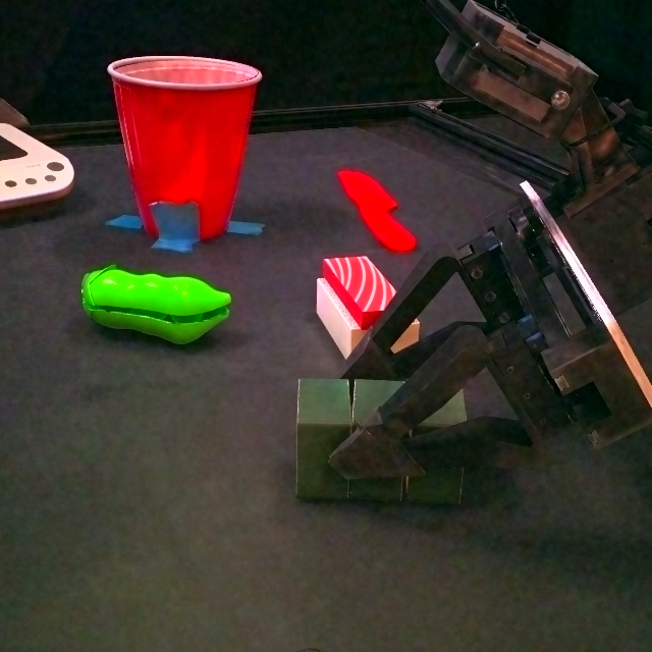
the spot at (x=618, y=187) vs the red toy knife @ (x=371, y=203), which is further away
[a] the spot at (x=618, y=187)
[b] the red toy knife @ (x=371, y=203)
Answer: b
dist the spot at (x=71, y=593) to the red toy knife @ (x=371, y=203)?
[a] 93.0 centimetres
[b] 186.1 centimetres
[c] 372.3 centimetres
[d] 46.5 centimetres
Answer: d
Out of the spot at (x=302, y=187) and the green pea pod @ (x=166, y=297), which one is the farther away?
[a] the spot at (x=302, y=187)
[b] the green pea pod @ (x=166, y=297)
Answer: a
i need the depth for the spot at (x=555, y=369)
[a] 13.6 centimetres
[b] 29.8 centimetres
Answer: b
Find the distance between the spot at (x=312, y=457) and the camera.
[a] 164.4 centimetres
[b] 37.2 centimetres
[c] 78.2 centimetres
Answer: b
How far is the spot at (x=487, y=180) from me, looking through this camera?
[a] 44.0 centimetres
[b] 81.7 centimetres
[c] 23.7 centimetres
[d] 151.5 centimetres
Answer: b
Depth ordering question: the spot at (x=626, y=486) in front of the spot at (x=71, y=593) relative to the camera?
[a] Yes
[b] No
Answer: b
